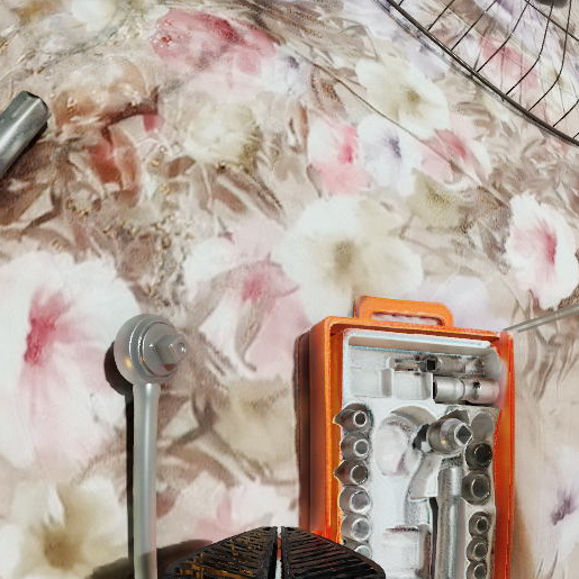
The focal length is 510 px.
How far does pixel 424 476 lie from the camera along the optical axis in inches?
9.12

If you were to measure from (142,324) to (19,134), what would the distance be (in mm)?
123

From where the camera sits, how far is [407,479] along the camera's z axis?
0.238 metres

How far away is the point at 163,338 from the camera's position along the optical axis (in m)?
0.209

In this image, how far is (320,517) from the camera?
21.3cm

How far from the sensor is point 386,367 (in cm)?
24.8

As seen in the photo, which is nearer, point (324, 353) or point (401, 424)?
point (324, 353)

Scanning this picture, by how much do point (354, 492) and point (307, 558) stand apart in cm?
8.8

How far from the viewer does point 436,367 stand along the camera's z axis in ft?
0.799

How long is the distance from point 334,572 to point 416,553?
0.143 m

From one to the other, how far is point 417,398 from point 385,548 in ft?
0.259

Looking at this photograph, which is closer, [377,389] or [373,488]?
[373,488]

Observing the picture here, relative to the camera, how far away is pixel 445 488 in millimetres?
228

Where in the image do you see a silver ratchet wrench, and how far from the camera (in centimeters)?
(142, 364), 20.3 centimeters

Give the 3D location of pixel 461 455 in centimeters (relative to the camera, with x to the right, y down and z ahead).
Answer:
(8.7, 8.2, 23.5)

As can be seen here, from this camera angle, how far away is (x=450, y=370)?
248 millimetres

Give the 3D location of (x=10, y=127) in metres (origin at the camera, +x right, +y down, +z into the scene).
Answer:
(-0.140, -0.086, 0.224)
